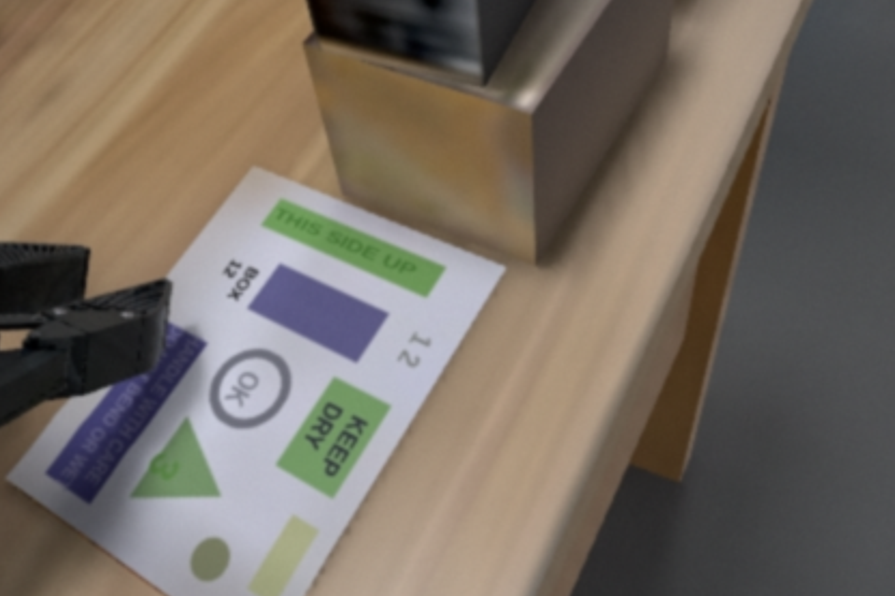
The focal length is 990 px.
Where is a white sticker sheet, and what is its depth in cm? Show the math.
Pixel: (310, 349)
Opposite edges: (133, 572), (388, 219)
Size in the image = √((388 - 133)² + (572 - 219)²) = 435 px
Real size ≈ 19.3 cm
Depth = focal length × real size / size in the image = 990 × 19.3 / 435 = 43.9 cm
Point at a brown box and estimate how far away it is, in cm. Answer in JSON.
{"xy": [579, 35], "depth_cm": 38.8}
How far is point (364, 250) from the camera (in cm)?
45.7
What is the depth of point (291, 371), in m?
0.42
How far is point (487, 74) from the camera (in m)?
0.38
